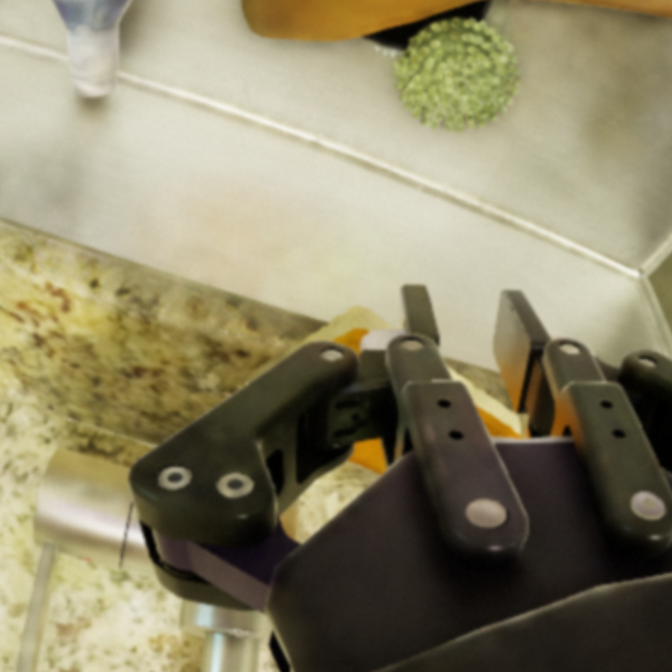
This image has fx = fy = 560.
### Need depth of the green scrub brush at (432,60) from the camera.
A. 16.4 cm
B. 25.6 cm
B.

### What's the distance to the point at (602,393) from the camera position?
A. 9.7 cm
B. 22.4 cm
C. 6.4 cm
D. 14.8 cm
A.

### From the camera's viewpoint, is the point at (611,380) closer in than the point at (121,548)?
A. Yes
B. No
A.

